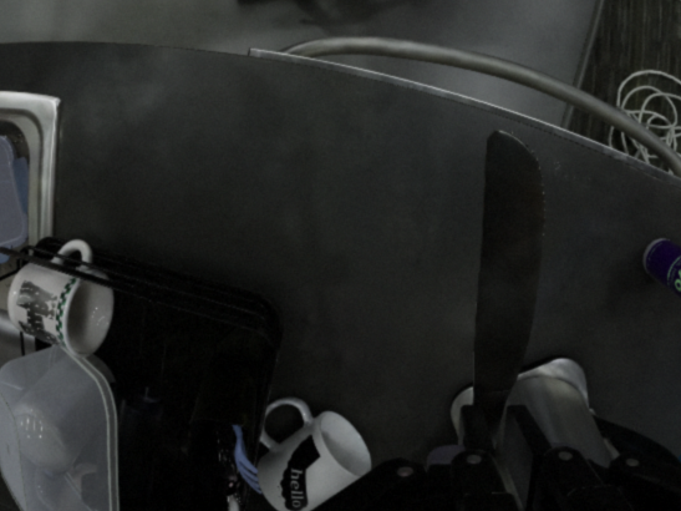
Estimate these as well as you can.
The purple pump bottle at column 670, row 267 is the target. How far do I shift sideways and vertically to align (metres)?
right by 0.237 m, then up by 0.033 m

The black dish rack at column 212, row 313 is the target. How far do I shift sideways and vertically to align (metres)?
left by 0.184 m, then up by 0.001 m

Check whether the clear plastic container at column 42, row 405 sits less than 0.62 m away from the jaw tips. Write 1 for yes and 0 for no.
1

How far away along the pointing direction is the black dish rack at column 212, row 313 from the gripper fingertips (metres)?
about 0.191 m

